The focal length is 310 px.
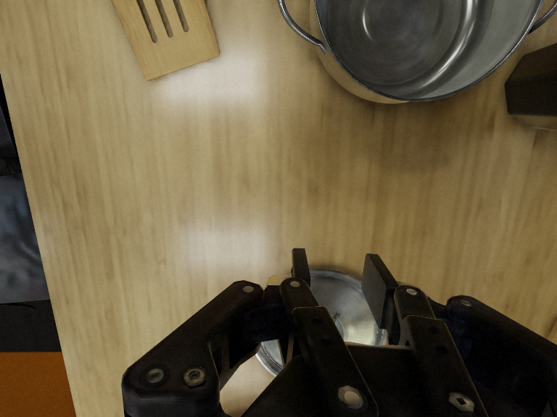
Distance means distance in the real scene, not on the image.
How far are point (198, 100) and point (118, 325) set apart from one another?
0.699ft

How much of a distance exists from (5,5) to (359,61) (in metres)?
0.25

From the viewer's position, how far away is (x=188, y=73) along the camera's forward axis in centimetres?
22.3

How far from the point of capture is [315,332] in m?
0.09

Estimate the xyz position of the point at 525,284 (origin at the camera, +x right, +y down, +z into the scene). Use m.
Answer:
(0.208, 0.064, 0.261)

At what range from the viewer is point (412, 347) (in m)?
0.09

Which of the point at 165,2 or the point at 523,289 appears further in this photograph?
the point at 523,289

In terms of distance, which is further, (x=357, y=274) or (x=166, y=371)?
(x=357, y=274)

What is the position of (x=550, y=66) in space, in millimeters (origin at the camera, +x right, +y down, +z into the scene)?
(157, -82, 179)

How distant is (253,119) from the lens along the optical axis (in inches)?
9.06

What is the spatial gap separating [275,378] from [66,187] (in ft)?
0.80

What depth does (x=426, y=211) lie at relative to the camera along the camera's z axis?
24.6 cm

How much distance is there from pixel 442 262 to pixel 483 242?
0.117 ft

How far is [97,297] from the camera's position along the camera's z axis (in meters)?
0.28

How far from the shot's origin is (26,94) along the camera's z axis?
0.23 metres

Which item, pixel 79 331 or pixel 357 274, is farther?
pixel 79 331

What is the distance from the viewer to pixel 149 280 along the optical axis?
10.60 inches

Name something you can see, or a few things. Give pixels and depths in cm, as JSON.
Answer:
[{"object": "wooden slotted spatula", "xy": [197, 51], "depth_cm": 21.6}]
